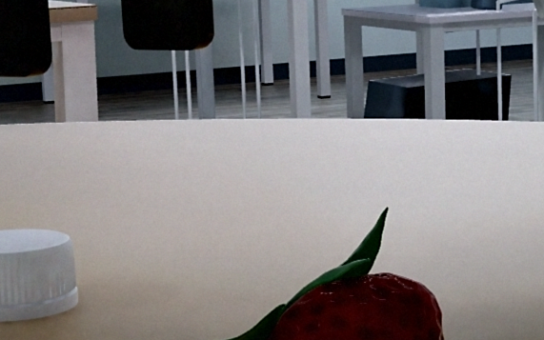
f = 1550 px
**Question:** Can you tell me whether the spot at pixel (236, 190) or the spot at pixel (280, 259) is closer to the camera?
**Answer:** the spot at pixel (280, 259)

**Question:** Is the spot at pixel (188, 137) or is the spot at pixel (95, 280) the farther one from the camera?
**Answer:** the spot at pixel (188, 137)

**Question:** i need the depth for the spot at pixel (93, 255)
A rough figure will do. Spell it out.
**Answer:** forty-four centimetres

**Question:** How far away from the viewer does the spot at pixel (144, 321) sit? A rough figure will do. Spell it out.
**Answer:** thirty-seven centimetres

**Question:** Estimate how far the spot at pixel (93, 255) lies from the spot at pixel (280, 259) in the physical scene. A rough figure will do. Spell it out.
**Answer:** five centimetres

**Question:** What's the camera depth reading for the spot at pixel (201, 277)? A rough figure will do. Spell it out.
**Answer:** forty-one centimetres

